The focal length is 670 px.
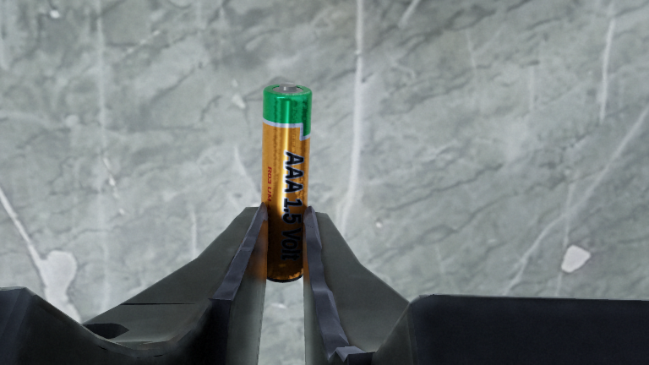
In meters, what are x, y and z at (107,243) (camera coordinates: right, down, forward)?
(-0.072, 0.020, 0.225)

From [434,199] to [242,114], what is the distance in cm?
6.9

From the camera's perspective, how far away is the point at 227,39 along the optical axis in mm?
200

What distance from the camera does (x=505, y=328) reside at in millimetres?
33

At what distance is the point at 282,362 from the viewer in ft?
0.801

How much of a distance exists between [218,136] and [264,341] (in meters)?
0.078

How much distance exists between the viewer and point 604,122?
0.214m

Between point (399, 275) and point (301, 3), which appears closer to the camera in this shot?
point (301, 3)

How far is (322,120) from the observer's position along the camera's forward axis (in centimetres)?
21.1

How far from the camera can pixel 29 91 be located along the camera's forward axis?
205 mm

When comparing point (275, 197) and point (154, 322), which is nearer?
point (154, 322)

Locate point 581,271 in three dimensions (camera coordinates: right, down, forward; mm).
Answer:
(90, 31, 234)

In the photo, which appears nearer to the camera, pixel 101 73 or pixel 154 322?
pixel 154 322

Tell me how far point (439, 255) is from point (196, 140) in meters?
0.090

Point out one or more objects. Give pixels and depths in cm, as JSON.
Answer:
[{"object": "orange battery", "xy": [278, 111], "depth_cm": 13.4}]

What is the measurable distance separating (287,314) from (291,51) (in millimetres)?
93

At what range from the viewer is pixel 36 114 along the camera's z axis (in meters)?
0.207

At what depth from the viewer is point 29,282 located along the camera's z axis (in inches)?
9.02
